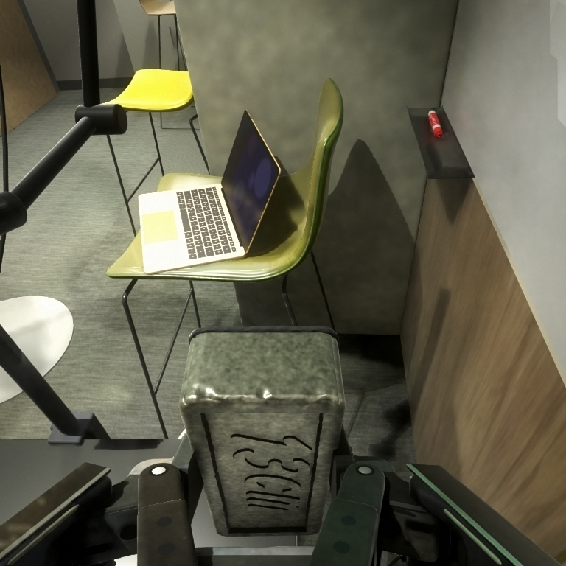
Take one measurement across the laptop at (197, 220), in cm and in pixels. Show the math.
Real size ≈ 35.2 cm
Edge pixels: (143, 265), (274, 159)
Size in pixels = sqrt((274 - 143)^2 + (265 - 159)^2) = 169 px
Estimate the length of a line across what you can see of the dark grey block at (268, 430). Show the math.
Real size ≈ 4.9 cm
Edge pixels: (186, 432), (341, 429)
Size in pixels = sqrt((341 - 186)^2 + (432 - 429)^2) = 155 px
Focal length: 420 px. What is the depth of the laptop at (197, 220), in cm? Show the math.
Distance = focal length * real size / size in pixels = 420 * 35.2 / 169 = 87.5 cm
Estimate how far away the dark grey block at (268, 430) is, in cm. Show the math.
Distance = focal length * real size / size in pixels = 420 * 4.9 / 155 = 13.3 cm
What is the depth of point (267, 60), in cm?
102.4
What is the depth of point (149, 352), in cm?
170.2
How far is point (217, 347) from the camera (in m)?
0.135
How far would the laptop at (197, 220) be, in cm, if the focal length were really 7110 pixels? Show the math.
Distance = focal length * real size / size in pixels = 7110 * 35.2 / 169 = 1480.9 cm
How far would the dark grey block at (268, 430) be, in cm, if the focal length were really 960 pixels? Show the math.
Distance = focal length * real size / size in pixels = 960 * 4.9 / 155 = 30.3 cm
